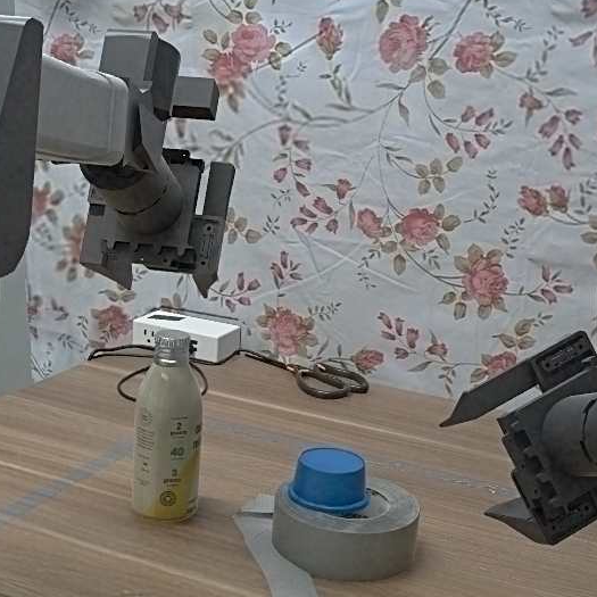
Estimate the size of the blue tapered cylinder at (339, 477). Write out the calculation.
Physical size ≈ 6.5 cm
Opposite edges: (294, 477), (365, 477)
Size in the image = 365 − 294 = 71 px
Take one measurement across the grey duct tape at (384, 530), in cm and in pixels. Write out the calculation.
Physical size ≈ 14.9 cm
Opposite edges: (265, 574), (419, 516)
Size in the image = √((419 − 265)² + (574 − 516)²) = 165 px
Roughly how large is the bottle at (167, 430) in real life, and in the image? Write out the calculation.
Physical size ≈ 15.2 cm
Opposite edges: (164, 521), (170, 367)
Size in the image = √((170 − 164)² + (521 − 367)²) = 154 px
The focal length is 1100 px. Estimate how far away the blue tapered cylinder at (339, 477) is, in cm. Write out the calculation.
Distance from the camera = focal length × physical size / size in the image = 1100 × 6.5 / 71 = 100.7 cm
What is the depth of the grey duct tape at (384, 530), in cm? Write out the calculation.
Distance from the camera = focal length × physical size / size in the image = 1100 × 14.9 / 165 = 99.3 cm
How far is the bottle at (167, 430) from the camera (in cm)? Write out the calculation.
Distance from the camera = focal length × physical size / size in the image = 1100 × 15.2 / 154 = 108.6 cm
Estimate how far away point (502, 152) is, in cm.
135.5
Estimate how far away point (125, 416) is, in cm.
133.0
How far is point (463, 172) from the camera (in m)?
1.38
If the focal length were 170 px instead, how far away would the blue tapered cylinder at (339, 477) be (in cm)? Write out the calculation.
Distance from the camera = focal length × physical size / size in the image = 170 × 6.5 / 71 = 15.6 cm
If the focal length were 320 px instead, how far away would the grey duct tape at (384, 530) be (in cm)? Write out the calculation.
Distance from the camera = focal length × physical size / size in the image = 320 × 14.9 / 165 = 28.9 cm
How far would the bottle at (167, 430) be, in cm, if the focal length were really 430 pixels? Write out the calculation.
Distance from the camera = focal length × physical size / size in the image = 430 × 15.2 / 154 = 42.4 cm
